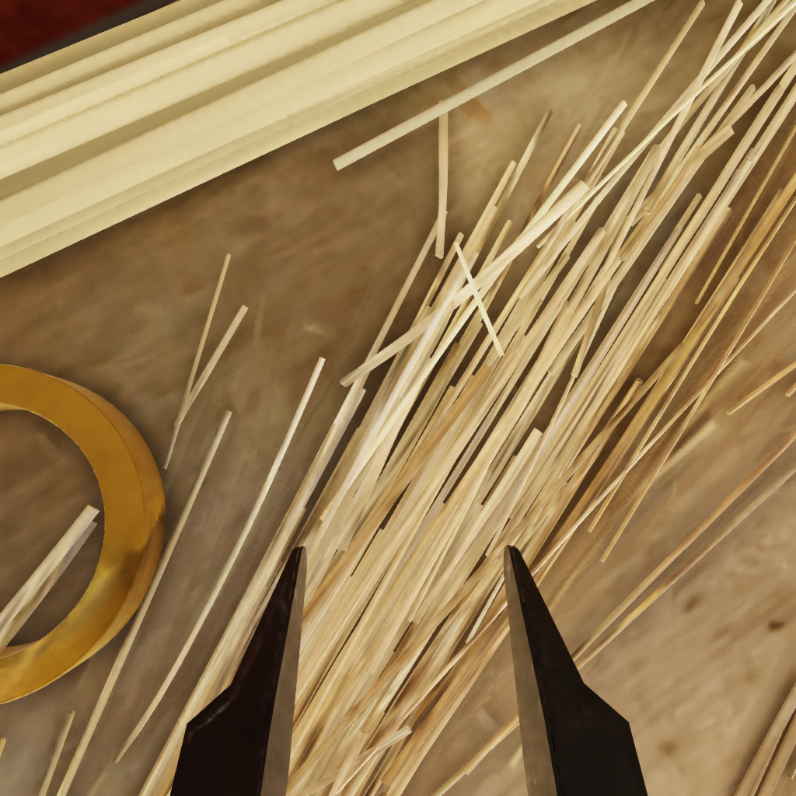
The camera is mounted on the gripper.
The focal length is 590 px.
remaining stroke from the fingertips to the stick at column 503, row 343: 0.093 metres
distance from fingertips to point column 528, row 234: 0.104 metres
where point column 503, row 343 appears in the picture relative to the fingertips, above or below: above
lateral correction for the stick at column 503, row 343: right: 0.034 metres
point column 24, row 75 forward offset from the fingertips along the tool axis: 0.127 metres
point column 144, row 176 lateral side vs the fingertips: left
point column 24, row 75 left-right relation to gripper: left
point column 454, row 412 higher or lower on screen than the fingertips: higher
